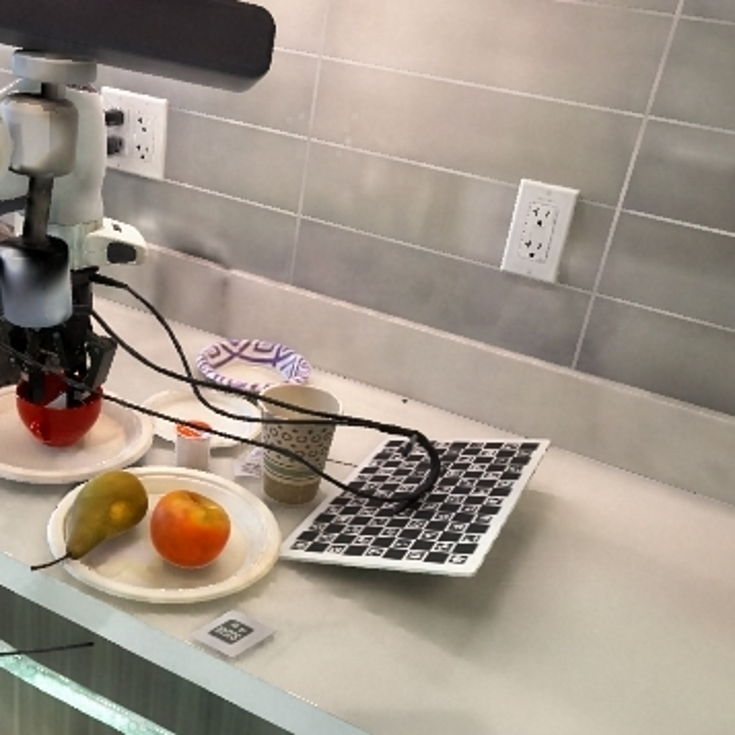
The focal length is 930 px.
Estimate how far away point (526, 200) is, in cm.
110.1
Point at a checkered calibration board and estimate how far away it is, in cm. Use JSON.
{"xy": [476, 491], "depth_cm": 94.9}
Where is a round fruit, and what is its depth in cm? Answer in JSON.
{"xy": [188, 513], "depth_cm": 83.0}
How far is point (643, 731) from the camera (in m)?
0.75
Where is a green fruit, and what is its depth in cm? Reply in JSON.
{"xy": [110, 513], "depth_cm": 86.0}
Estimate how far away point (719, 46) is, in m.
0.96
